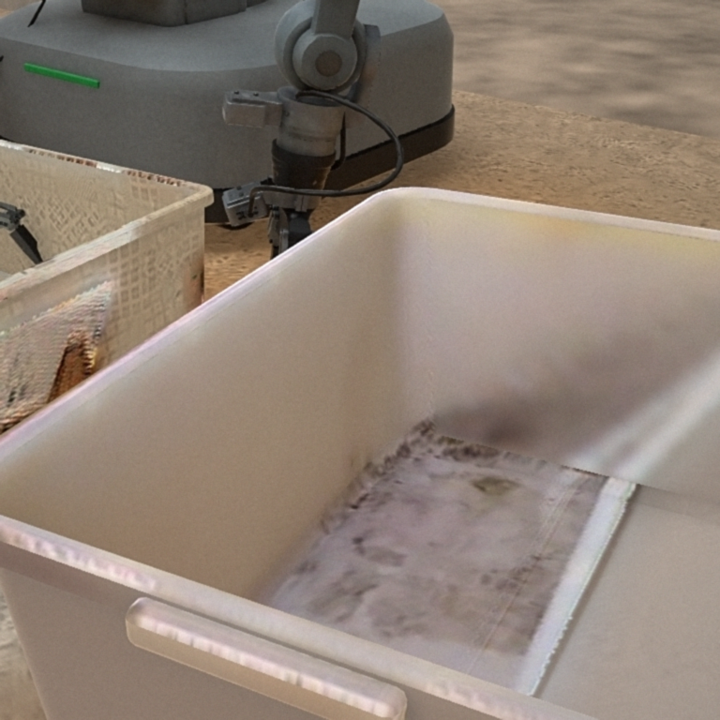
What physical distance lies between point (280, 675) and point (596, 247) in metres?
0.537

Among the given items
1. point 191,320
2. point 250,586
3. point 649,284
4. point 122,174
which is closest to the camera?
point 191,320

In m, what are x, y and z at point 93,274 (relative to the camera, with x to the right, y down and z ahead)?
(-0.246, -0.079, 0.974)

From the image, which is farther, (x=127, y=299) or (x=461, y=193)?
(x=127, y=299)

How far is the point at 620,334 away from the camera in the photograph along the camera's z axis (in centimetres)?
86.7

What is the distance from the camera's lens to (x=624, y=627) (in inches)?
30.24

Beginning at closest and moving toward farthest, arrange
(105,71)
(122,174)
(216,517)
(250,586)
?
(216,517) < (250,586) < (122,174) < (105,71)

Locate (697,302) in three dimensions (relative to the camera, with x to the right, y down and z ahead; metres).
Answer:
(0.266, -0.045, 0.829)

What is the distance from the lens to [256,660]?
1.356 feet

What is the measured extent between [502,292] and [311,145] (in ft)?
0.999

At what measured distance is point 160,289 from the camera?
3.477 ft

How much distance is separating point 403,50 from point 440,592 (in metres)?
0.925

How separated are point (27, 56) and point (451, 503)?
36.57 inches

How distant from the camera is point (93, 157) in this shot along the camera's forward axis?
56.06 inches

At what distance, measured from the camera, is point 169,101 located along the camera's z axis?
4.269 feet

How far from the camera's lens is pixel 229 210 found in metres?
1.118

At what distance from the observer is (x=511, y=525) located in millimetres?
878

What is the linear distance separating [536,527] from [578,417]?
0.105m

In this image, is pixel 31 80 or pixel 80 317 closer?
pixel 80 317

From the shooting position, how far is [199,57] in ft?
4.300

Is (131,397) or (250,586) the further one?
(250,586)

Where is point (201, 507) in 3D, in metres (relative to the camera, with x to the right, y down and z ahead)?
(-0.107, 0.100, 0.712)

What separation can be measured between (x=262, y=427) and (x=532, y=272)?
27.3cm
